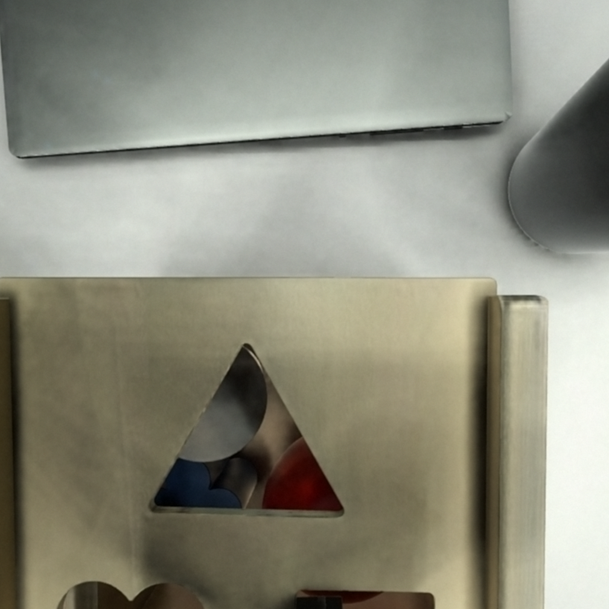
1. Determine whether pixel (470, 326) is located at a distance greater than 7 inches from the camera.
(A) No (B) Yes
A
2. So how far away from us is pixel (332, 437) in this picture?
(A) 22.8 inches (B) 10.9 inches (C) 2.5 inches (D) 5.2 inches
D
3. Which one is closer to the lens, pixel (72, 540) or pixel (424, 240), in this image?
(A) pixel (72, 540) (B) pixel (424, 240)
A
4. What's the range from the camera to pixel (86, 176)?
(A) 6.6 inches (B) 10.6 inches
B
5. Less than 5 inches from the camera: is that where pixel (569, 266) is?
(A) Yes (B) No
B
